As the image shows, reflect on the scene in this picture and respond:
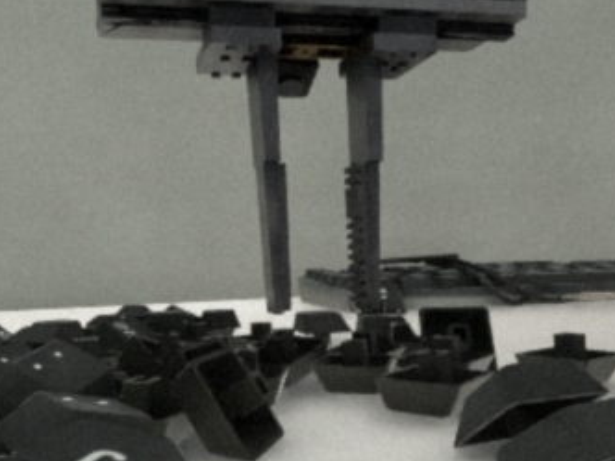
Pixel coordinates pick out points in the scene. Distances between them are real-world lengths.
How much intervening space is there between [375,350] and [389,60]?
0.408ft

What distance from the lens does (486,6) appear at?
248 millimetres

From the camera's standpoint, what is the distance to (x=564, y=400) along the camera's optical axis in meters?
0.11

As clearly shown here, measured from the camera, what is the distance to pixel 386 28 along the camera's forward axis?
0.24 m

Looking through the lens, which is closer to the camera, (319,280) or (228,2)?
(228,2)

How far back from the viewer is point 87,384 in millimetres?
110

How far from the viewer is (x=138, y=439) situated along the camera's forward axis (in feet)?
0.24

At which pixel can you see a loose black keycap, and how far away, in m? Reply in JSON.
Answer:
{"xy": [217, 410], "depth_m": 0.100}

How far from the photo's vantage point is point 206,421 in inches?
4.01

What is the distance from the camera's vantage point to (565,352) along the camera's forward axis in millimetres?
157

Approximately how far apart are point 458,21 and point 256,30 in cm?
8.1

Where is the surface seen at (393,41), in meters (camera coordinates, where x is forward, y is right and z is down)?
(0.239, 0.030, -0.069)

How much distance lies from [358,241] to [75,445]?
0.18 m

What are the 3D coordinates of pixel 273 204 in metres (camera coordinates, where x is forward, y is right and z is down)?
(0.235, -0.013, -0.009)

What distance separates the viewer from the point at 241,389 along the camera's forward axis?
0.11 metres

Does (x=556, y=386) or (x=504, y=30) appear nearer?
(x=556, y=386)

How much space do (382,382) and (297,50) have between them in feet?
0.53

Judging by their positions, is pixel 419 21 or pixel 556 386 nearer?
pixel 556 386
